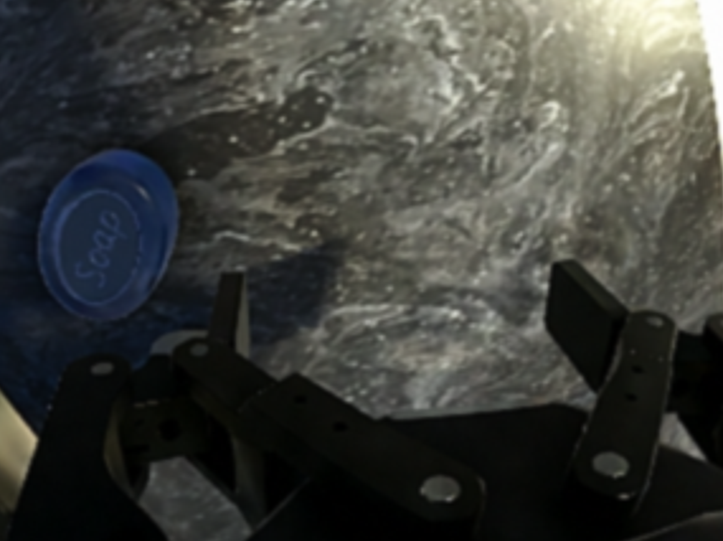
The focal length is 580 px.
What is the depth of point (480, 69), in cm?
23.0
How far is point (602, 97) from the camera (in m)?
0.232
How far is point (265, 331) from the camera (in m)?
0.275
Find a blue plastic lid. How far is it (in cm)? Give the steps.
Position in the image: (95, 262)
Opposite edges: (46, 209), (169, 258)
Size in the image = √((169 − 46)² + (258 − 209)²) = 132 px
Actual size ≈ 5.6 cm
Distance from the camera = focal length × actual size / size in the image = 580 × 5.6 / 132 = 24.6 cm
